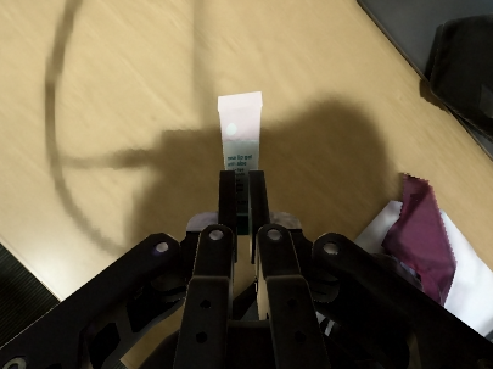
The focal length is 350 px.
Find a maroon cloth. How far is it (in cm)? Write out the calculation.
Pixel: (426, 255)
Edges: (389, 228), (452, 248)
Apparent size = sqrt((452 - 389)^2 + (248 - 228)^2) = 66 px
Actual size: about 5.5 cm
Depth = focal length * actual size / apparent size = 350 * 5.5 / 66 = 29.2 cm
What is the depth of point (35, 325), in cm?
9.1
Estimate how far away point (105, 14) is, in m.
0.271
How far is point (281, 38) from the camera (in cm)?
30.6
